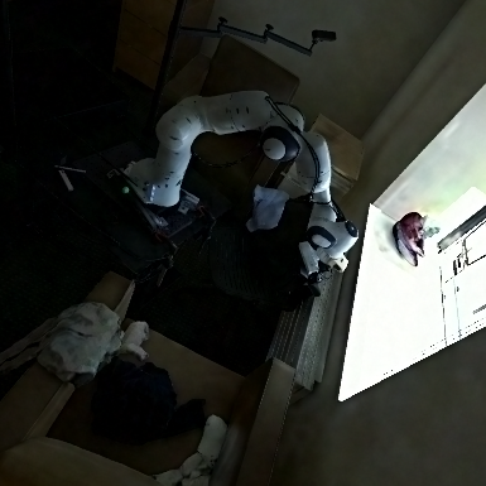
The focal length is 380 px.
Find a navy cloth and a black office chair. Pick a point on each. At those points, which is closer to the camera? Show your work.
Navy cloth: at (125, 391), depth ≈ 127.4 cm
Black office chair: at (255, 282), depth ≈ 190.8 cm
Depths: 127.4 < 190.8
Closer to the camera: navy cloth
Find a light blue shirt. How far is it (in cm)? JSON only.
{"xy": [265, 206], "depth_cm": 188.9}
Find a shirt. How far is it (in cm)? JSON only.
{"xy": [91, 342], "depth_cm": 112.8}
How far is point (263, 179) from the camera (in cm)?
235.9
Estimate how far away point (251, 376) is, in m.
1.498
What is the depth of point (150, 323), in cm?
200.8
